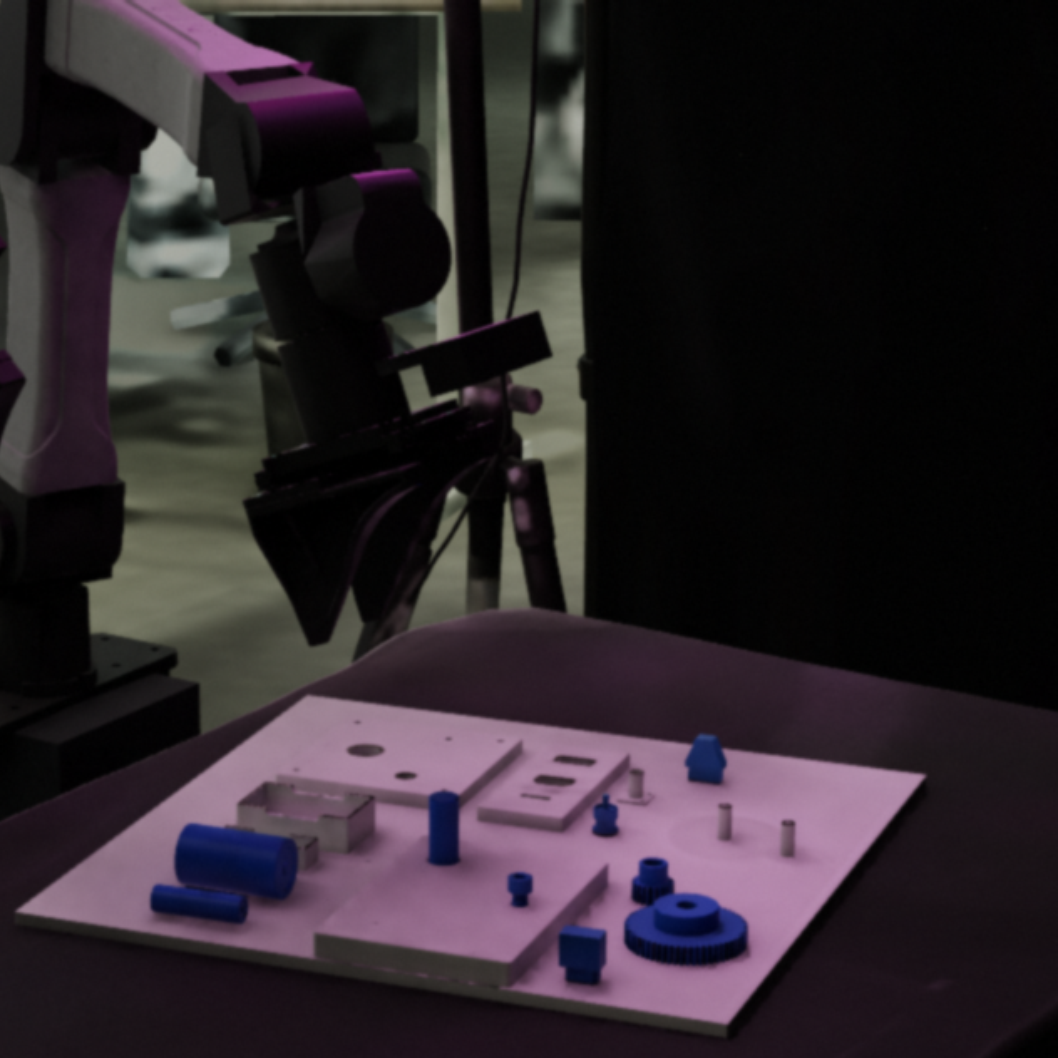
### Tell me the width of the blue disc gear at (x=724, y=938) in the real world. Measure in m.
~0.06 m

### Estimate the distance that separates the thin blue rod at (x=191, y=908) and the blue disc gear at (x=724, y=938). Measure in m.
~0.27 m

